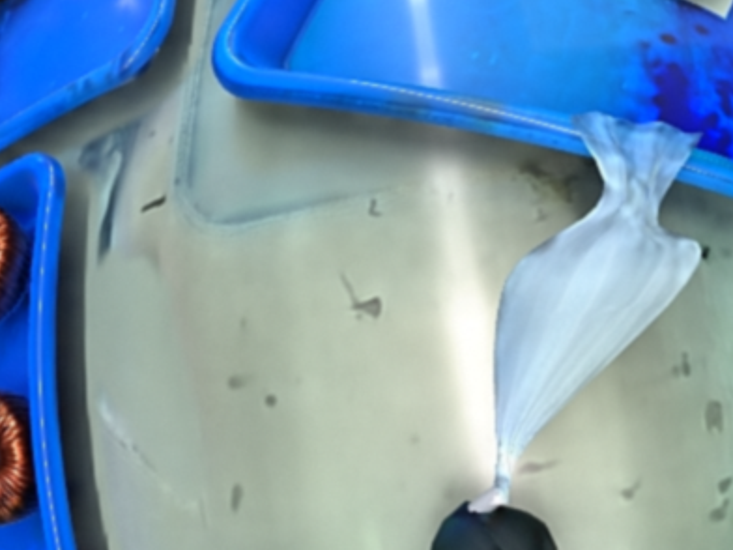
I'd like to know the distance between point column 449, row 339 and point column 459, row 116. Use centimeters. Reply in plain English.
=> Measured point to point, point column 449, row 339 and point column 459, row 116 are 6.9 centimeters apart.
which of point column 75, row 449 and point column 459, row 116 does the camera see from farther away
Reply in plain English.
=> Looking at point column 75, row 449 and point column 459, row 116, the one further back is point column 75, row 449.
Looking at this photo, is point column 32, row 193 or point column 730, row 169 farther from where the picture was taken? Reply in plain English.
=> Of point column 32, row 193 and point column 730, row 169, the more distant from the viewpoint is point column 32, row 193.
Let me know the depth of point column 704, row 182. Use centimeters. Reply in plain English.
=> From where the picture was taken, point column 704, row 182 is about 13.7 centimeters away.
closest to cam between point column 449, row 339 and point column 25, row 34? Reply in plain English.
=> Between point column 449, row 339 and point column 25, row 34, the one closer to the camera is point column 449, row 339.
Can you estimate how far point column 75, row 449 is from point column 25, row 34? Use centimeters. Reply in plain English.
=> The straight-line distance between point column 25, row 34 and point column 75, row 449 is 25.0 centimeters.
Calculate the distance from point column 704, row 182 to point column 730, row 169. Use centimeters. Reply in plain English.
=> A string stretched from point column 704, row 182 to point column 730, row 169 would measure 0.9 centimeters.
